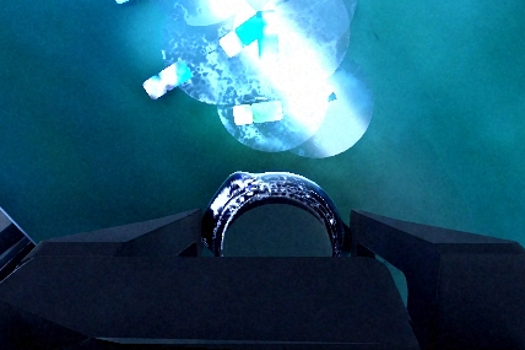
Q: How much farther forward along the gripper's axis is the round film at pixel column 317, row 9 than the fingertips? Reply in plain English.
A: About 2.2 cm, forward only.
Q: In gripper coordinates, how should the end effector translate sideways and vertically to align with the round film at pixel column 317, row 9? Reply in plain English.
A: The gripper should go 1.5 cm right and 7.7 cm up.
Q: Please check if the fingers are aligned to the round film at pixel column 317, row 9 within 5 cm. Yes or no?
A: no
